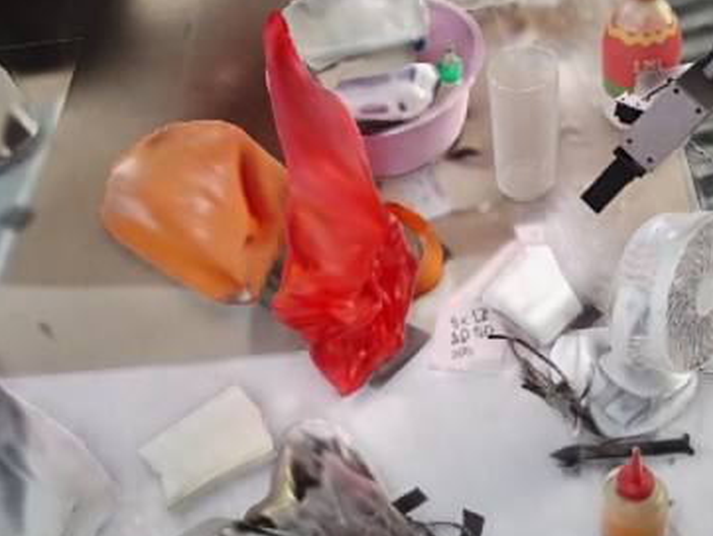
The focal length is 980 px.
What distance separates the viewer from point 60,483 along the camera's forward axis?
3.295 feet

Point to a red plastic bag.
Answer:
(345, 263)

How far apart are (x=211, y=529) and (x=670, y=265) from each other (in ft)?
1.625

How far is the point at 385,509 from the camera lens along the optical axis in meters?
0.973

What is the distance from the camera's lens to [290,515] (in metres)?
0.935

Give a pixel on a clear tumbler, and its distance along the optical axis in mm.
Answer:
(515, 113), 1129 mm

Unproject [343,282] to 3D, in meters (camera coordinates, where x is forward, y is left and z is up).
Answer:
(1.004, 0.013, -0.015)

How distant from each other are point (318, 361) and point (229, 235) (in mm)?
187

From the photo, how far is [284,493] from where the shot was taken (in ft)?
3.157

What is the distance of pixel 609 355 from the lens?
102.3 centimetres

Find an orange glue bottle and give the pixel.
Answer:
[623,521]

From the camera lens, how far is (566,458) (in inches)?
39.87

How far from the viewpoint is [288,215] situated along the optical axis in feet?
3.471

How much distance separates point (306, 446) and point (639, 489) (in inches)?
13.94

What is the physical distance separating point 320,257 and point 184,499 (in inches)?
11.68

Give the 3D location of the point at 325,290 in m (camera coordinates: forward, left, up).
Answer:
(1.027, 0.031, -0.023)

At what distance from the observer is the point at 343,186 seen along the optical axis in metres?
0.985

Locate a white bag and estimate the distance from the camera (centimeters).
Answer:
[379, 0], 122.7 centimeters
